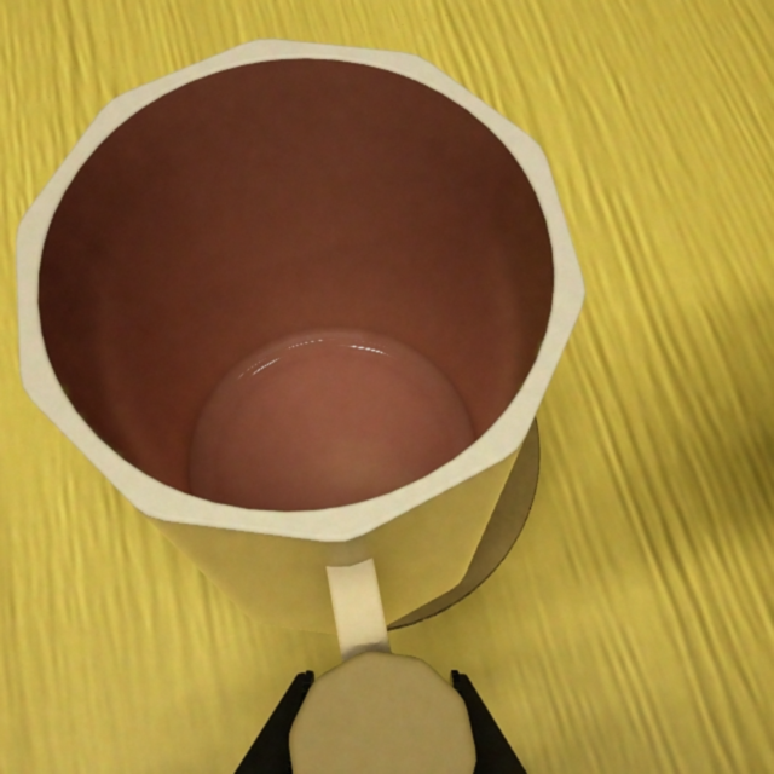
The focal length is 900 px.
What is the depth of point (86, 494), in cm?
24.3
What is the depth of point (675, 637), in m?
0.228
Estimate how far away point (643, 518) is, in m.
0.240
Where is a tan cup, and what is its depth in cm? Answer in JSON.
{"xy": [402, 265], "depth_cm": 19.4}
